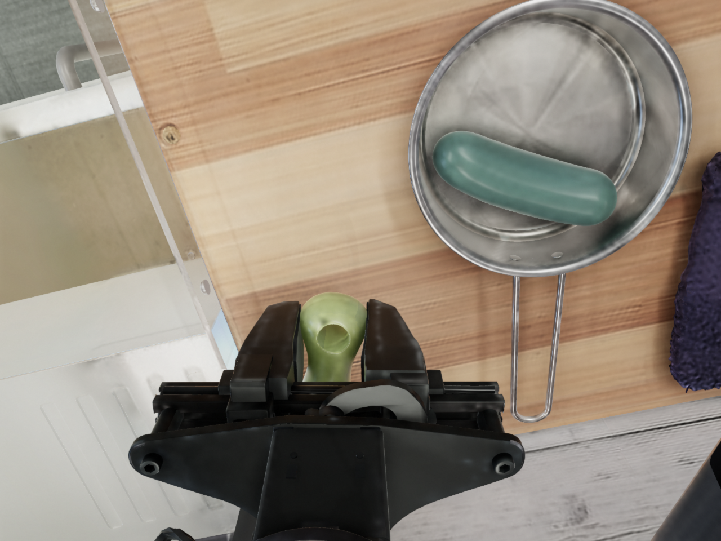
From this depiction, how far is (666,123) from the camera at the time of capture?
0.704 feet

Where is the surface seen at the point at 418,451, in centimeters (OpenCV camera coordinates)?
(1.5, 4.7, 15.3)

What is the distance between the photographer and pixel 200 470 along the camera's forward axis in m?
0.16

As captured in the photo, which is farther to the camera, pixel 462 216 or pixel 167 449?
pixel 462 216

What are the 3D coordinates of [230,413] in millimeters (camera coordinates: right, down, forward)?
(-36, 39, 161)

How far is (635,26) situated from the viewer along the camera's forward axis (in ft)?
0.63

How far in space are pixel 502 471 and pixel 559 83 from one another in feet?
0.49

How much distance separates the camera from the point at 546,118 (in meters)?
0.23

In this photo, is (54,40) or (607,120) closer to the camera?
(607,120)

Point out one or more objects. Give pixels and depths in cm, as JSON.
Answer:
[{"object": "green rounded cylinder", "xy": [481, 172], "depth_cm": 21.4}]

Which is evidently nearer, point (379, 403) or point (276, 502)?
point (276, 502)

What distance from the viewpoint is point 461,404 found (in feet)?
0.55

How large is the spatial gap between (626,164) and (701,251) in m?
0.05

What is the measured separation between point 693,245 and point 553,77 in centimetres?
9.2

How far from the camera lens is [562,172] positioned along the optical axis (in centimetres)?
22.1

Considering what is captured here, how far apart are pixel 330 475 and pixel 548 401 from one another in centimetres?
14.9

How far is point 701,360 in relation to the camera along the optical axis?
26.2cm

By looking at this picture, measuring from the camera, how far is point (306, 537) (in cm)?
10.6
